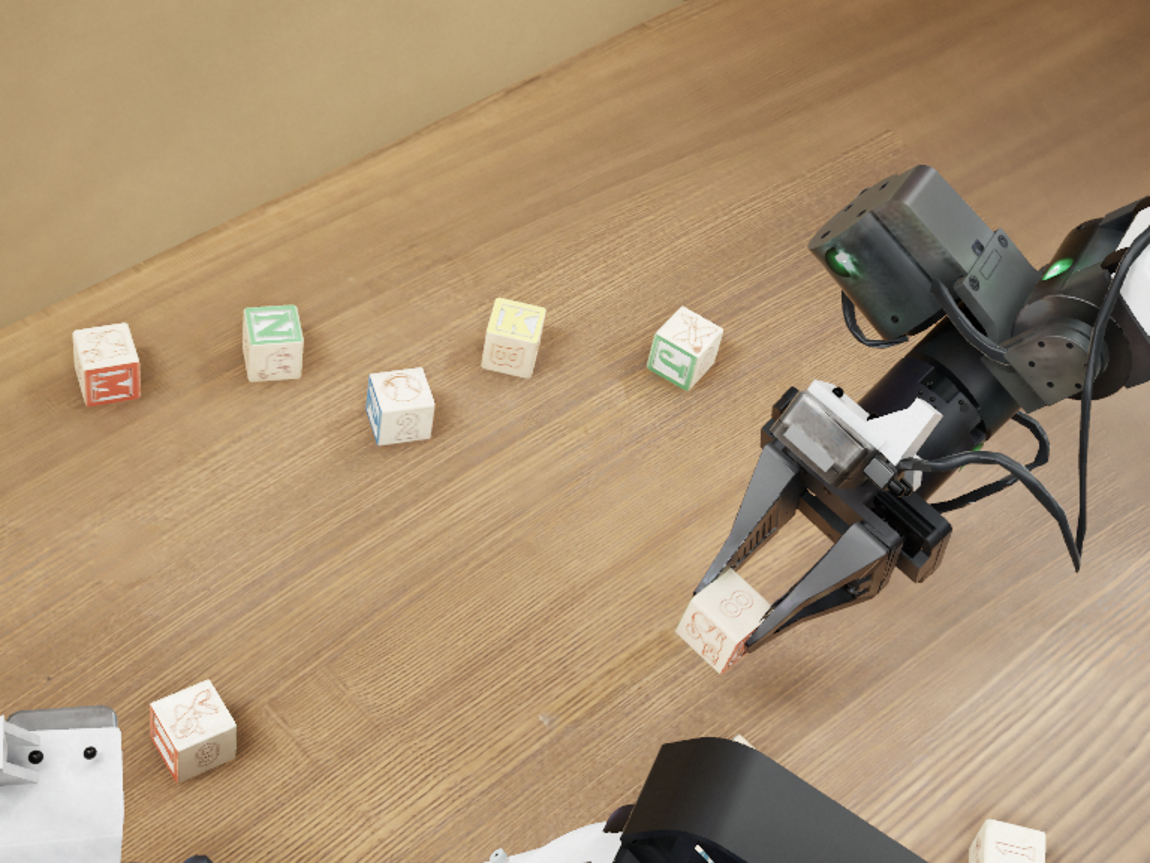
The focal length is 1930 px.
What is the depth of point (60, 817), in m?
0.703
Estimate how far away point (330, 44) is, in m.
1.131
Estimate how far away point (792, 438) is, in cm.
84.1
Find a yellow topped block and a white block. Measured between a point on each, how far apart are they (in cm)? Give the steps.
Yellow topped block: at (508, 337), depth ≈ 109.2 cm
White block: at (101, 364), depth ≈ 103.2 cm
Gap across the image ≈ 21.6 cm
Depth gap = 109.2 - 103.2 = 6.0 cm
Distance = sqrt(gap across the image^2 + depth gap^2) = sqrt(21.6^2 + 6.0^2) = 22.4 cm
